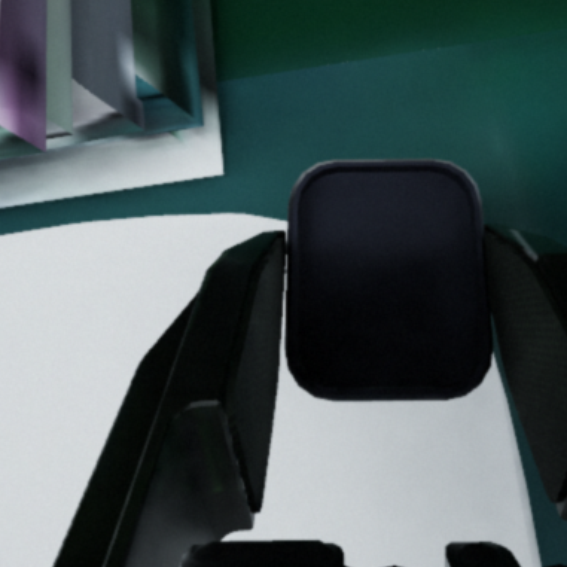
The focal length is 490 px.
depth to the watch case at (372,223):
10.1 cm
depth of the spot at pixel (113,103):
14.7 cm
the spot at pixel (20,409) camera distance:
18.5 cm
the spot at pixel (110,101) distance from viewpoint:
14.6 cm
3D distance between the watch case at (372,223) and the spot at pixel (69,130):
9.2 cm
the spot at pixel (69,130) depth:
14.1 cm
proximity winner the spot at pixel (301,279) vs the spot at pixel (374,454):
the spot at pixel (301,279)
